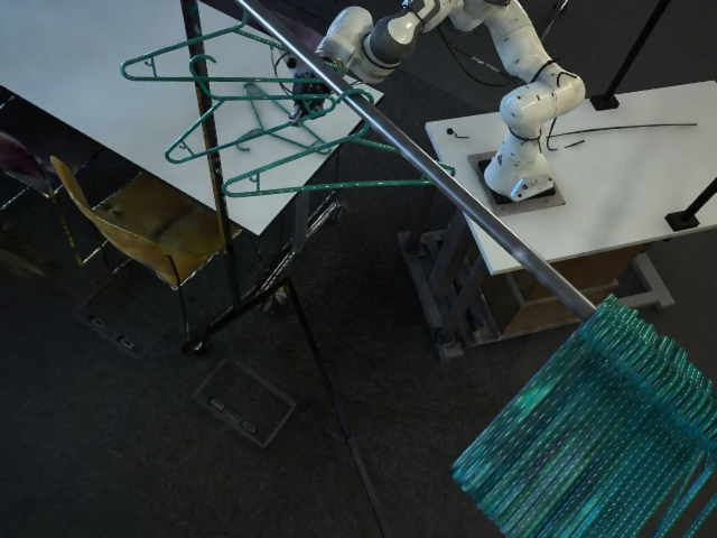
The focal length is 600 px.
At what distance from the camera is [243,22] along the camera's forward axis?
1080mm

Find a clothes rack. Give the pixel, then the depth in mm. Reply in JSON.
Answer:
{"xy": [428, 164], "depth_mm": 836}

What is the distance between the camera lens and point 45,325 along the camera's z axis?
2.343m

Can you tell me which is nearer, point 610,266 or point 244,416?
point 610,266

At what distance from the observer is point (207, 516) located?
80.67 inches

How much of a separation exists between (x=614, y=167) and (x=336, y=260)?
117.0 centimetres

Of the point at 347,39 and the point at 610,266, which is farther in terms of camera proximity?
the point at 610,266

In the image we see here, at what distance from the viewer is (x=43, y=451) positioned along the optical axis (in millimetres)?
2104

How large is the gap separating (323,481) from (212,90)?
1.423m

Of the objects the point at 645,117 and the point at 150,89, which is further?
the point at 645,117

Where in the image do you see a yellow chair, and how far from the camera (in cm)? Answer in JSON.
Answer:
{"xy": [161, 238], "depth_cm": 213.9}

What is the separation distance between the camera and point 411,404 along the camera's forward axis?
2.328 metres

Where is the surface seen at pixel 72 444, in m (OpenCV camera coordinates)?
(-1.010, 0.619, 2.125)

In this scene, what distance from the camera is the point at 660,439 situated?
0.768 meters

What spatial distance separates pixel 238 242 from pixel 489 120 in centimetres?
118.4

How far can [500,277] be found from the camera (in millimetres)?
2293

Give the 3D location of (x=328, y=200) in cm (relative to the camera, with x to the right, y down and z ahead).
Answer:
(-13.8, -32.0, 279.9)

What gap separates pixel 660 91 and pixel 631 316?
168.4 cm

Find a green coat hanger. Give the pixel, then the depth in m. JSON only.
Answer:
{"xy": [298, 96], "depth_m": 1.269}

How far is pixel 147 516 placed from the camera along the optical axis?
79.93 inches
